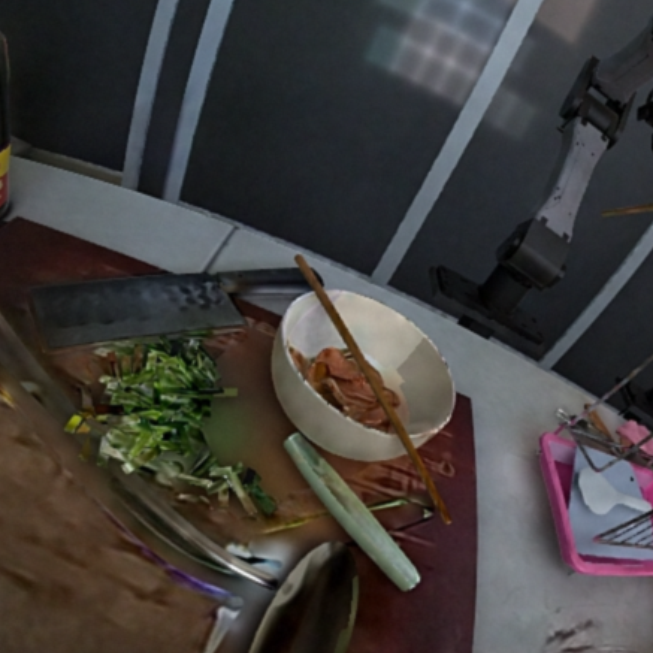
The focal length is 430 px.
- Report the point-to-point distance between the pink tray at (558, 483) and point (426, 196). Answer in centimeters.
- Around 105.7cm.
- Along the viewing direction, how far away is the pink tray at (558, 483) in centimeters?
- Around 35.3cm.
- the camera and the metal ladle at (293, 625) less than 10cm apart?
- No.
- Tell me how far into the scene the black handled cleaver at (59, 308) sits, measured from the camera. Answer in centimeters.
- Around 29.9cm.
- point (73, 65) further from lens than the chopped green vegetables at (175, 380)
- Yes.
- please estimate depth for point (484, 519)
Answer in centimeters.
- Around 34.0cm.
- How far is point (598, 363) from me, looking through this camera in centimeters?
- Around 153.4cm.
